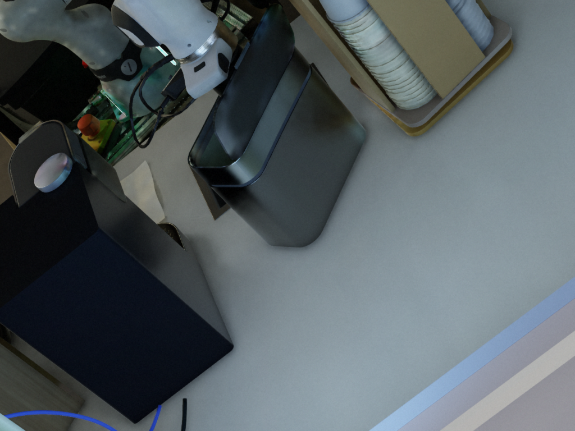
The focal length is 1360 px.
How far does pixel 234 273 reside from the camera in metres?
2.188

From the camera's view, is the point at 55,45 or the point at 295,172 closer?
the point at 295,172

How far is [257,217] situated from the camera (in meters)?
2.094

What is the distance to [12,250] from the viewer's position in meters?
1.976

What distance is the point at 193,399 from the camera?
81.36 inches

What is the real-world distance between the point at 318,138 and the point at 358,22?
21.0cm

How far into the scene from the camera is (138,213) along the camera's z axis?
212.7cm

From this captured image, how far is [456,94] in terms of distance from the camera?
2117 mm

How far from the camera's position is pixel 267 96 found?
6.612 feet

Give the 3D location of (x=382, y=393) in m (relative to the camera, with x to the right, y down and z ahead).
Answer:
(0.129, 0.243, 1.854)

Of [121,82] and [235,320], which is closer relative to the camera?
[235,320]

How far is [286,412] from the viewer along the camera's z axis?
1.938 meters

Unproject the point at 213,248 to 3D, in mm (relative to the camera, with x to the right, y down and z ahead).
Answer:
(-123, 55, 2257)

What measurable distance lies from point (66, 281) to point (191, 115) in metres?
0.690

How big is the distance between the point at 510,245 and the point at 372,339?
0.773ft

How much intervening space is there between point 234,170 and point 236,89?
131 millimetres

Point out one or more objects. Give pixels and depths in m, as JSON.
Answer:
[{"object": "dark grey bin", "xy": [304, 147], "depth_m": 2.082}]
